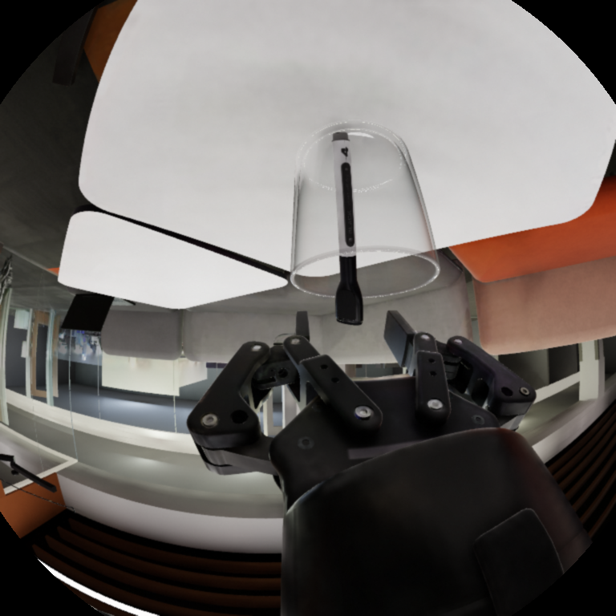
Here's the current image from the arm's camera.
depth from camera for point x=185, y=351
156.9 centimeters.

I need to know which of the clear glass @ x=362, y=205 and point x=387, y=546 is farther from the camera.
The clear glass @ x=362, y=205.

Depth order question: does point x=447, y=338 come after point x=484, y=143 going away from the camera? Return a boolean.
True

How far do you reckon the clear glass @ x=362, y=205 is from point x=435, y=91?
8.5 centimeters.

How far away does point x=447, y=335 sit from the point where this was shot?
107.3 centimeters.

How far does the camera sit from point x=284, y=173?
16.8 centimeters.

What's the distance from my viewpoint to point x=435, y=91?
8.8 centimeters.

